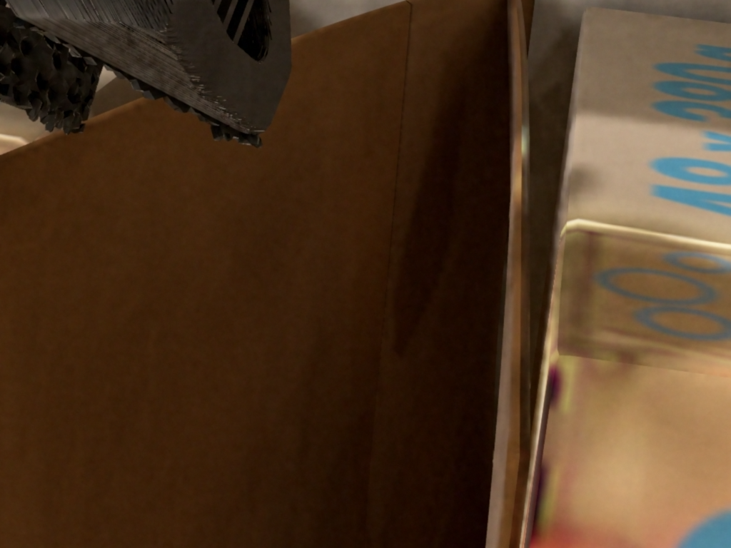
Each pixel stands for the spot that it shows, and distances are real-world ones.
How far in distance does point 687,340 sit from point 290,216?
0.553 ft

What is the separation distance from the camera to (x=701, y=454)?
285 mm

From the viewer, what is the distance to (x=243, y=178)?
1.355ft

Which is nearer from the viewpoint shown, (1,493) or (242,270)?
(1,493)

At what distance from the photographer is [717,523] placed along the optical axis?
0.945ft

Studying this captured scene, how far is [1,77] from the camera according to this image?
27.5 centimetres

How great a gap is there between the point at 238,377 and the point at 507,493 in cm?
12.5

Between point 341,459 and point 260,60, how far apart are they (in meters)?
0.254

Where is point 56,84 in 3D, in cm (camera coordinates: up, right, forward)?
(3.1, -5.1, 29.0)

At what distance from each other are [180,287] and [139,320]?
2.0 centimetres

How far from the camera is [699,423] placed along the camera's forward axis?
0.930 feet

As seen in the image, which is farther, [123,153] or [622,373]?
[123,153]

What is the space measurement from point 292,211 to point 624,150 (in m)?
0.087

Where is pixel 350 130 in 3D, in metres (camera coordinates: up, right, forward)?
(0.038, -0.004, 0.468)

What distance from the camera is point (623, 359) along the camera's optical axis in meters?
0.284

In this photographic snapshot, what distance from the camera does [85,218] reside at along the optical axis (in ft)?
1.132

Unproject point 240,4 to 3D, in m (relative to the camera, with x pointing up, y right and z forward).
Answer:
(0.040, -0.019, 0.264)

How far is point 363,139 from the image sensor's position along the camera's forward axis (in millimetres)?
477

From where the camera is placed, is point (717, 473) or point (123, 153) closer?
point (717, 473)

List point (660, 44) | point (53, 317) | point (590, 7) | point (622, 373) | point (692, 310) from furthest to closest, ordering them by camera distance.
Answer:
point (590, 7)
point (660, 44)
point (53, 317)
point (692, 310)
point (622, 373)

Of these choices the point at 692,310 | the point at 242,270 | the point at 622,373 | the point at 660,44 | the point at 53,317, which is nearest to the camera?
the point at 622,373

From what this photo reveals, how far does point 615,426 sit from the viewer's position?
0.936ft

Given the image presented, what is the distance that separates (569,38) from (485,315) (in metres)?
0.100
